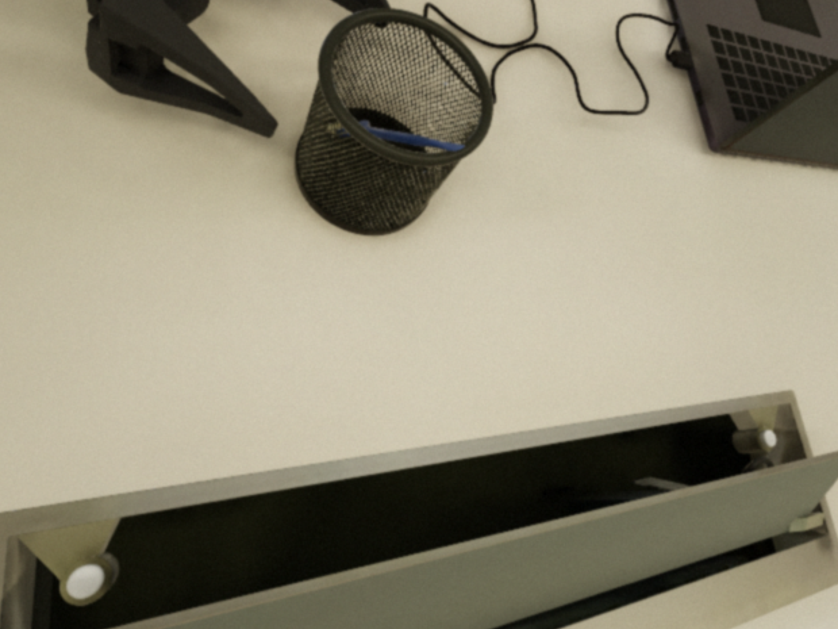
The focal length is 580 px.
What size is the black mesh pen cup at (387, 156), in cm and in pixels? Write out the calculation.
True size ~ 12.5 cm
Opposite edges: (369, 235), (422, 16)
Apparent size = sqrt((422 - 369)**2 + (235 - 16)**2) = 225 px
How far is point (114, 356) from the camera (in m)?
0.273
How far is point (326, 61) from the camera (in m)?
0.265
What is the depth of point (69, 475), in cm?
25.1
